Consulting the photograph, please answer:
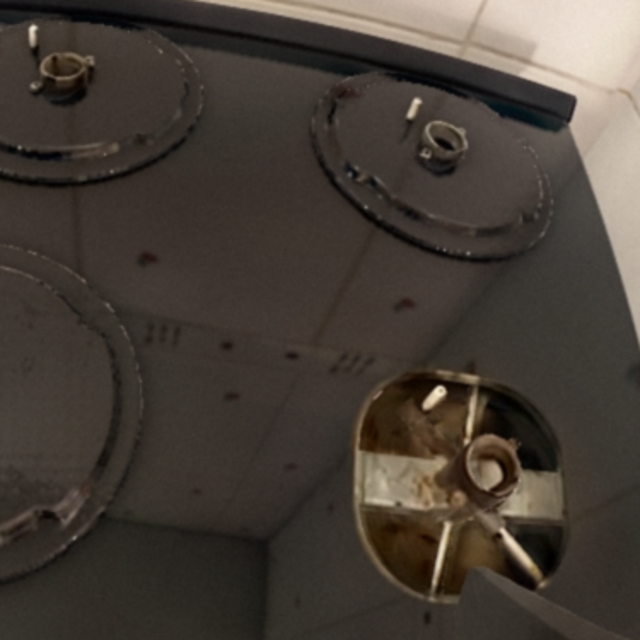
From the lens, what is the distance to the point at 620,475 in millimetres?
313

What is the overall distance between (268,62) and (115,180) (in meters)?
0.15

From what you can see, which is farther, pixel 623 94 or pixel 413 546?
pixel 623 94

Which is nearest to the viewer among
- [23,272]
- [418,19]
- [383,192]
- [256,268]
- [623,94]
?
[23,272]

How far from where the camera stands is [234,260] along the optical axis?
319 millimetres

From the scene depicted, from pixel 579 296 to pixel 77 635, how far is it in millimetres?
321

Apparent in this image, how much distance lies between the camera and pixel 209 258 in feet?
1.03

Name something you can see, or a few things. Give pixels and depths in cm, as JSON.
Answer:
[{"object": "burner stem", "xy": [461, 499], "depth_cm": 27.3}]

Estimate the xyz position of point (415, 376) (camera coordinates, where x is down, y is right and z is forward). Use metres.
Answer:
(0.027, 0.046, 0.314)

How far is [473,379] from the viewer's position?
0.32m

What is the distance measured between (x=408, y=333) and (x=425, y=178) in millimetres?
107

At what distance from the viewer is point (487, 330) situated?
0.34m

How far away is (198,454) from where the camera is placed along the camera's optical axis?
10.24 inches

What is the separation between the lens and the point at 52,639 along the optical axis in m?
0.20

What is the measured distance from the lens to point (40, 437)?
0.775ft

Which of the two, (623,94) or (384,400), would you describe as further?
(623,94)

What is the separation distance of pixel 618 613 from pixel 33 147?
1.242 feet

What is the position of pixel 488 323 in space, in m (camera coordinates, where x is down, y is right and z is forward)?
(0.002, 0.090, 0.341)
